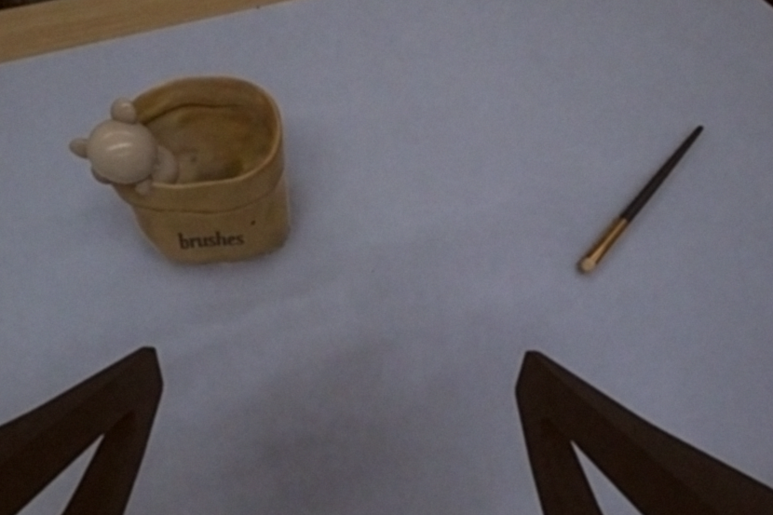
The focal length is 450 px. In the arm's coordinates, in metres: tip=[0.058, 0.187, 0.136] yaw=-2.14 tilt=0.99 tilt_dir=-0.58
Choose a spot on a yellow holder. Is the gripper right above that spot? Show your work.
Yellow holder: at (204, 143)
Where the gripper would land: (335, 424)
Gap right in the image: about -0.081 m
Gap up in the image: about 0.144 m
Image right, in the arm's axes = (cos(yaw), sin(yaw)) = (cos(-2.14), sin(-2.14)) = (-0.539, -0.842)
Image up, in the arm's axes = (-sin(yaw), cos(yaw)) = (0.842, -0.539)
Move = gap right * image right + gap up * image up = -0.081 * (-0.539, -0.842) + 0.144 * (0.842, -0.539) = (0.165, -0.009) m
Goal = tip + move = (0.058, 0.187) + (0.165, -0.009) = (0.223, 0.178) m
Distance to move = sqrt(0.165^2 + (-0.009)^2) = 0.165 m
Lined up (within 0.02 m)? 0.165 >= 0.02, so no
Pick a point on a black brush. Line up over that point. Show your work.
Black brush: at (586, 264)
Where the gripper would land: (335, 424)
Gap right in the image: about 0.138 m
Gap up in the image: about 0.088 m
Image right, in the arm's axes = (cos(yaw), sin(yaw)) = (cos(-2.14), sin(-2.14)) = (-0.539, -0.842)
Image up, in the arm's axes = (-sin(yaw), cos(yaw)) = (0.842, -0.539)
Move = gap right * image right + gap up * image up = 0.138 * (-0.539, -0.842) + 0.088 * (0.842, -0.539) = (0.000, -0.164) m
Goal = tip + move = (0.058, 0.187) + (0.000, -0.164) = (0.058, 0.023) m
Distance to move = sqrt(0.000^2 + (-0.164)^2) = 0.164 m
Lined up already (within 0.02 m)? 0.164 >= 0.02, so no
